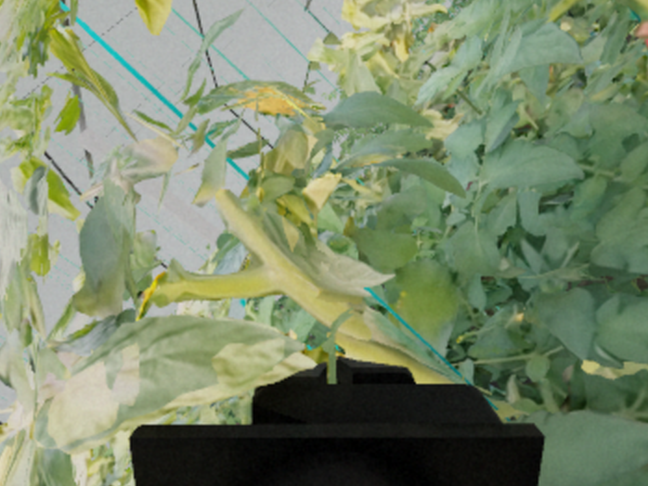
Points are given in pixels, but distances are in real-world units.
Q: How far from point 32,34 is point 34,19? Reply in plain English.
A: approx 0.5 centimetres
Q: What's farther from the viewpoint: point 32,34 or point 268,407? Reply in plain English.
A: It would be point 32,34.
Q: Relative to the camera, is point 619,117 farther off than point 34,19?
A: yes
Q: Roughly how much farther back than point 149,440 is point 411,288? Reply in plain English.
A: Estimated 31.5 centimetres.
